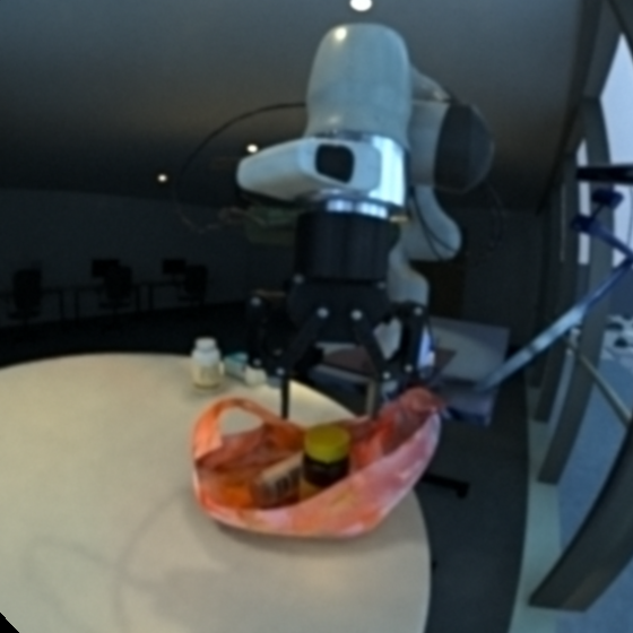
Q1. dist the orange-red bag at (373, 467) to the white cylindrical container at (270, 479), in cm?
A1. around 11.9cm

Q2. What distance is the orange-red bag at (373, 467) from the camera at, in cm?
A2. around 22.7cm

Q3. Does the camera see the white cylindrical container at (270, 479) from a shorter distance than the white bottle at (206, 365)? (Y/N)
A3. Y

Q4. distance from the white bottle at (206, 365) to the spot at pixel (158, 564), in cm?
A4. around 38.5cm

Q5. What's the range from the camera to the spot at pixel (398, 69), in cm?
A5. around 17.7cm

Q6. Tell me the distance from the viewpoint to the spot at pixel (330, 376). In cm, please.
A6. around 73.4cm

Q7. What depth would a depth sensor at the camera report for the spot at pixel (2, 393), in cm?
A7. around 38.1cm

